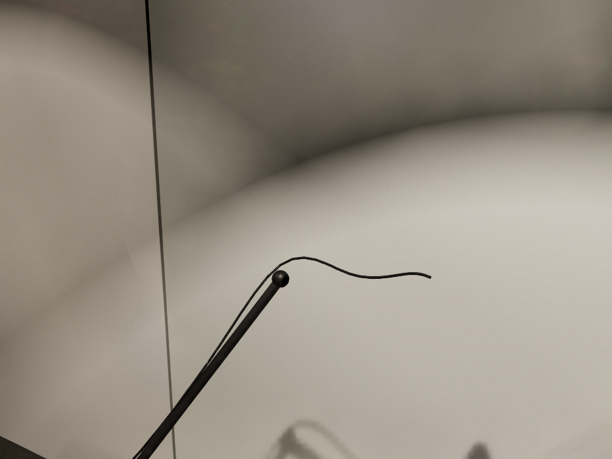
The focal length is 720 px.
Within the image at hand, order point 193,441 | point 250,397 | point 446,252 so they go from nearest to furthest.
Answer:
1. point 446,252
2. point 250,397
3. point 193,441

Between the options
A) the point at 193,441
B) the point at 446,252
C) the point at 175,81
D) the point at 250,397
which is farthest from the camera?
the point at 193,441

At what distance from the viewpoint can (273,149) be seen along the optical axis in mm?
1701

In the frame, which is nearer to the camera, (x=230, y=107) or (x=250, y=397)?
(x=230, y=107)

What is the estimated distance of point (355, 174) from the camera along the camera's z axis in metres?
1.609

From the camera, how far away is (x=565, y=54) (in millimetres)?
1314

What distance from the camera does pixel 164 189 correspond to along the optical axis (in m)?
1.920

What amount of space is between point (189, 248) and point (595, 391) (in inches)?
41.62

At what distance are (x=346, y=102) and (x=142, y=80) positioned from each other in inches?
23.27

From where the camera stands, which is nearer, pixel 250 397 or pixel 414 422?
pixel 414 422

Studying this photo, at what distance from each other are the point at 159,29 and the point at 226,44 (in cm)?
20.8

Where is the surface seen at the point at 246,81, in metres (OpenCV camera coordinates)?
(-0.141, -0.350, 1.685)

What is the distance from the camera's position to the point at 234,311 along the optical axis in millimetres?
1920

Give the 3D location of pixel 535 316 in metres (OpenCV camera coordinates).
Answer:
(0.476, 0.180, 1.490)

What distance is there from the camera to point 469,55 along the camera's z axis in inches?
55.24

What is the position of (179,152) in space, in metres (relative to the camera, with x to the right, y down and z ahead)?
(-0.330, -0.200, 1.855)

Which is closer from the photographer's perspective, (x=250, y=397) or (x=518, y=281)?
(x=518, y=281)

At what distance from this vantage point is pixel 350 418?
5.976ft

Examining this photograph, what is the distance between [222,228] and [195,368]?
469 millimetres

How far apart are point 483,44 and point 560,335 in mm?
608

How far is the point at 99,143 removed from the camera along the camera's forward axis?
199.5 centimetres

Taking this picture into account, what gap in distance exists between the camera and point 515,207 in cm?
144.5

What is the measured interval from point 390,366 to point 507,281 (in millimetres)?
375
